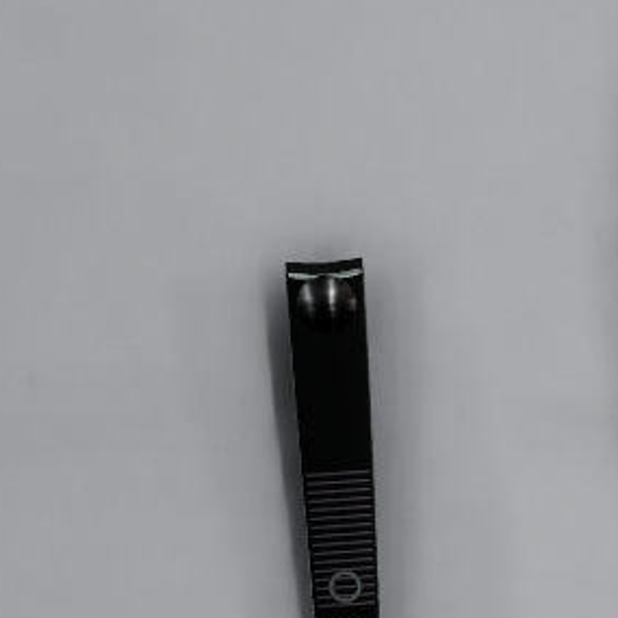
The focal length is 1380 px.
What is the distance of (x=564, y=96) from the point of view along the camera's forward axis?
0.663ft

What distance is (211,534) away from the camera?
7.55 inches

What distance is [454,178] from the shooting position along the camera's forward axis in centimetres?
20.0

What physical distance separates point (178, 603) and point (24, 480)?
0.028 metres

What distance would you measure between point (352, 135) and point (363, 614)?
6.9cm

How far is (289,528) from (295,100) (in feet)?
0.203

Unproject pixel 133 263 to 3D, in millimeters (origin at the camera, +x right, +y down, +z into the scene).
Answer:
(-25, -6, 199)

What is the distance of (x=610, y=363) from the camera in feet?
0.639

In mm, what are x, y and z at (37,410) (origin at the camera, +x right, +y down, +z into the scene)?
(-38, 14, 195)

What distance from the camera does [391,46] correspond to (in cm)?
20.4

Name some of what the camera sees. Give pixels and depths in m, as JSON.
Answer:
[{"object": "metal nail clipper", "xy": [354, 584], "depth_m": 0.182}]

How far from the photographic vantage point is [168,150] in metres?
0.202

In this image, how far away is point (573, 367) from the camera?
0.195 m

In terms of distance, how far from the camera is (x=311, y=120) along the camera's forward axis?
0.202 meters

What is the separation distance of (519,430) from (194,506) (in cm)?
4.7
